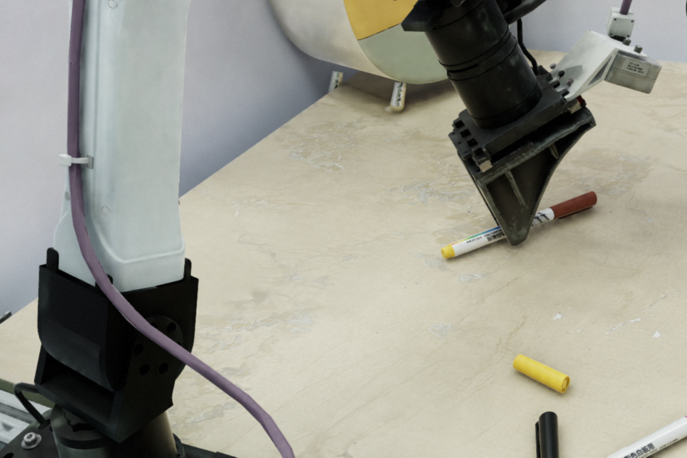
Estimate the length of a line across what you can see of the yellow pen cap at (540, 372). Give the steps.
Actual span ≈ 4.1 cm
Edge pixels: (514, 359), (568, 386)
Apparent span = √((568 - 514)² + (386 - 359)²) = 60 px
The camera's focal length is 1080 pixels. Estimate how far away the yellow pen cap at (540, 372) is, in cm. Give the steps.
Distance from the camera = focal length × actual span / apparent span = 1080 × 4.1 / 60 = 73.8 cm
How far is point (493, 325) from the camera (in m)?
0.78
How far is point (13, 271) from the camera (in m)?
0.94
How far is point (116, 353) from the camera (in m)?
0.58
